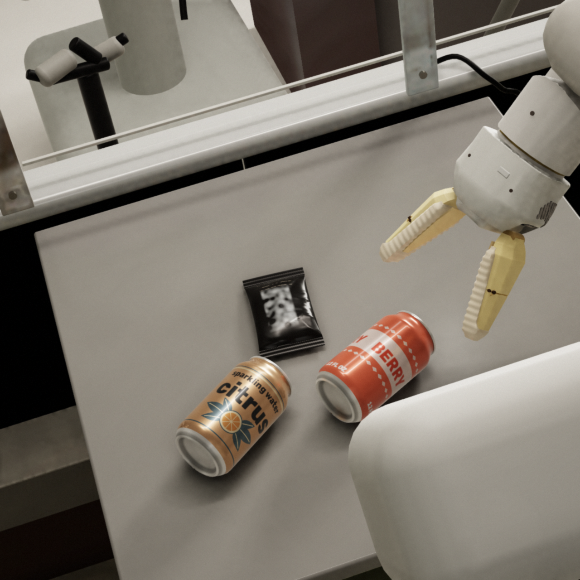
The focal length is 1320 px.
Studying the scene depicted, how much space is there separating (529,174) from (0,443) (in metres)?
1.03

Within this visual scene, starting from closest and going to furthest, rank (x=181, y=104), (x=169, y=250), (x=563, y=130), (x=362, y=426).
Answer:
(x=362, y=426) < (x=563, y=130) < (x=169, y=250) < (x=181, y=104)

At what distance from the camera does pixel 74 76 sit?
2282 millimetres

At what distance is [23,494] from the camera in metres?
1.86

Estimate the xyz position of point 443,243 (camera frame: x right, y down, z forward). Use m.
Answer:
(0.170, -0.052, 1.455)

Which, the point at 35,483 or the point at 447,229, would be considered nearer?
the point at 447,229

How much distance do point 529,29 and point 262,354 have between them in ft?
2.14

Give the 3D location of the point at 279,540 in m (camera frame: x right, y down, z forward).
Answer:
(-0.009, 0.228, 1.200)

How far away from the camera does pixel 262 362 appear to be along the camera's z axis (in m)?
1.28

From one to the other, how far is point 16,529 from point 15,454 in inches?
5.98

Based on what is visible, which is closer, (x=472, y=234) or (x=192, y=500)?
(x=192, y=500)

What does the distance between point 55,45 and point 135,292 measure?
5.245 ft

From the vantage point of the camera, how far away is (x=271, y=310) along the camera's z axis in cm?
139.0

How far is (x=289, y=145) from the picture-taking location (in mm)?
1735

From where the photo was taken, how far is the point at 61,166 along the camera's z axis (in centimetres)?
165.9

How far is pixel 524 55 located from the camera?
1.67 m

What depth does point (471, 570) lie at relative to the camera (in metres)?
0.57
